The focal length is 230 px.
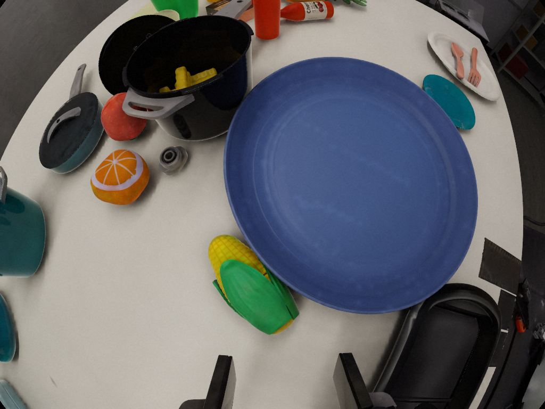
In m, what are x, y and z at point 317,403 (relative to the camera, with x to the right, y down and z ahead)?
(0.041, 0.181, 0.154)

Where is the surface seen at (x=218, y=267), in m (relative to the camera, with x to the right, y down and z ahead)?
(-0.038, 0.045, 0.157)

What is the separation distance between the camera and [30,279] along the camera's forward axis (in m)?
0.174

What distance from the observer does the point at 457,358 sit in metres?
0.155

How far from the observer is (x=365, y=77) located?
0.223 metres

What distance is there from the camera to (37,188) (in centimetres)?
20.8

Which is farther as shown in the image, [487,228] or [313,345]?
[487,228]

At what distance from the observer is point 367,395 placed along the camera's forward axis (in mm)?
68

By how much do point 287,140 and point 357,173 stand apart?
72 millimetres

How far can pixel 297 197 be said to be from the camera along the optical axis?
19.5cm

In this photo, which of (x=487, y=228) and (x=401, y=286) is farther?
(x=487, y=228)

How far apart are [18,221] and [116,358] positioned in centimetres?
18.4

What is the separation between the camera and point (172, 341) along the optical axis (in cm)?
16.9

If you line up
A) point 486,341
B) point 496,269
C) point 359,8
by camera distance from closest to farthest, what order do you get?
point 486,341 → point 496,269 → point 359,8

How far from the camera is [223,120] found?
0.635 ft

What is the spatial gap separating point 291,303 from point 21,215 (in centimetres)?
30.1

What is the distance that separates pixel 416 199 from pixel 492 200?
0.485ft
